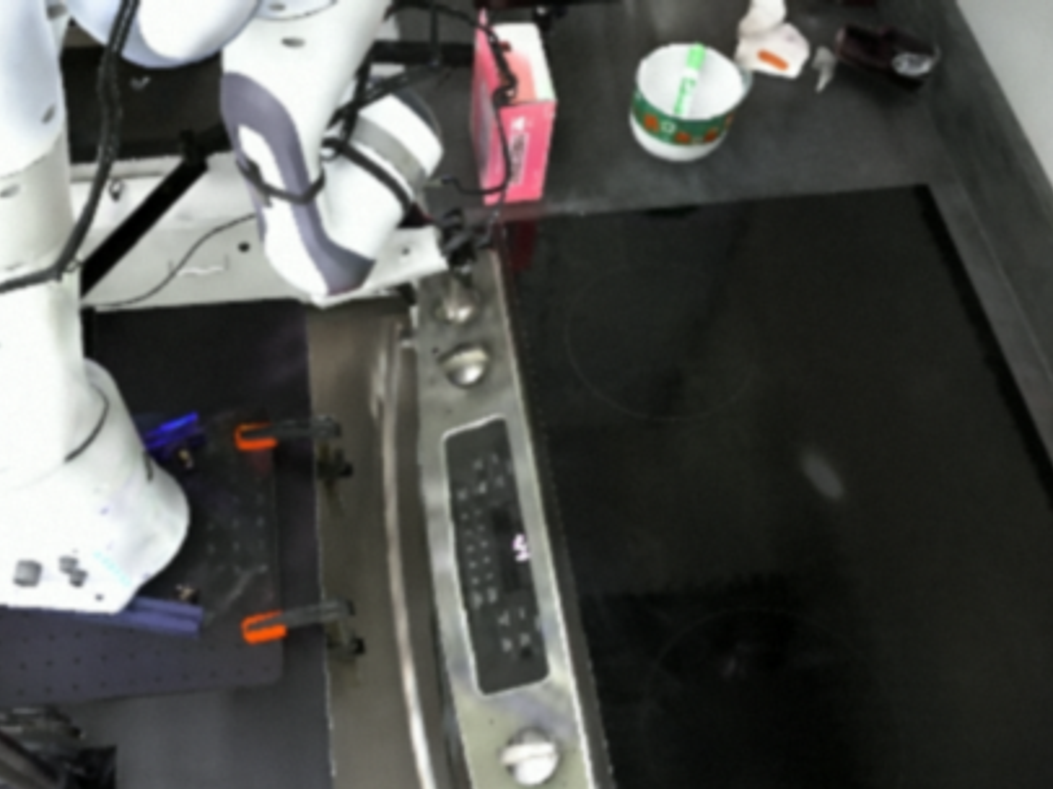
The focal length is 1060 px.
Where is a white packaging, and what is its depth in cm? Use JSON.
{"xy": [779, 55], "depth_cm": 135.2}
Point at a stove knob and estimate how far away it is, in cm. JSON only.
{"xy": [532, 766], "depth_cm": 94.4}
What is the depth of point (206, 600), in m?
1.04
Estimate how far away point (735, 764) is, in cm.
94.5
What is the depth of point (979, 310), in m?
1.18
